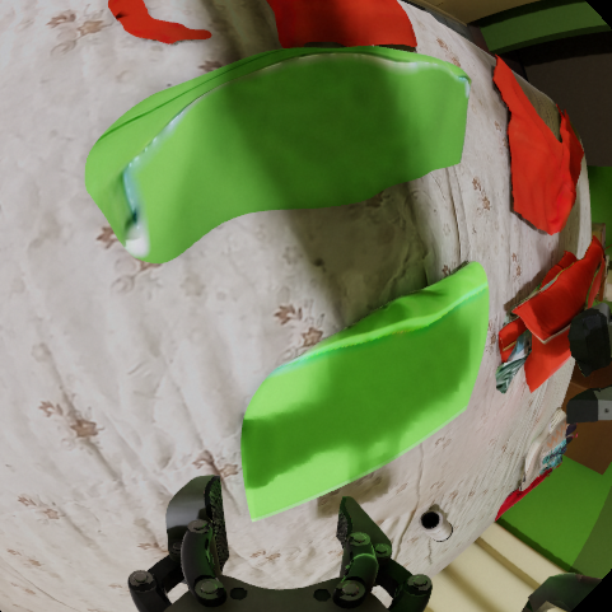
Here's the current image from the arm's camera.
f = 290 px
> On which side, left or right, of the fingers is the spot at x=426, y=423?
Right
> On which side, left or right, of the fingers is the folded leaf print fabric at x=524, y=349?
Right
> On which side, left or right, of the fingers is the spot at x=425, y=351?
Right
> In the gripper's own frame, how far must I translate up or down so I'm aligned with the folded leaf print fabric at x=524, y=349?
Up by 62 millimetres
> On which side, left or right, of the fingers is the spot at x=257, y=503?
Left
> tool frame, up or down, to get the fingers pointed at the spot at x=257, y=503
Down
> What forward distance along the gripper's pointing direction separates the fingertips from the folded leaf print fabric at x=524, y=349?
135 millimetres
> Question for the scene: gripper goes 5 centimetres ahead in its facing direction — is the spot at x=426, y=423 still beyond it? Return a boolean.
True
